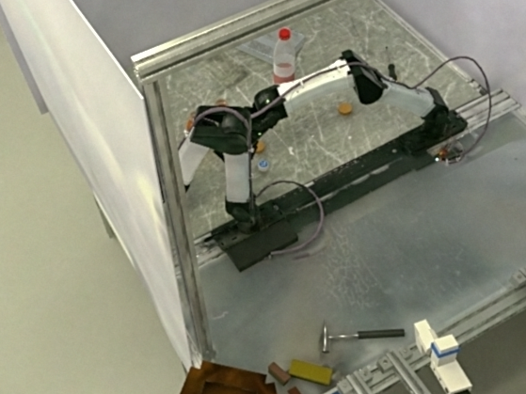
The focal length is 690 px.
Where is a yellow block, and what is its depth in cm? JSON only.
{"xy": [321, 376], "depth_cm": 158.4}
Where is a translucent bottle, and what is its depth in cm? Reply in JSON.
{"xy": [283, 56], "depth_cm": 199.5}
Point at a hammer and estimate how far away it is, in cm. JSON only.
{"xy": [367, 334], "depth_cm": 164.1}
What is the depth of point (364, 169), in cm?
193.6
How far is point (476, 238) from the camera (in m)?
1.791
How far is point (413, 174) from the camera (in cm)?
191.5
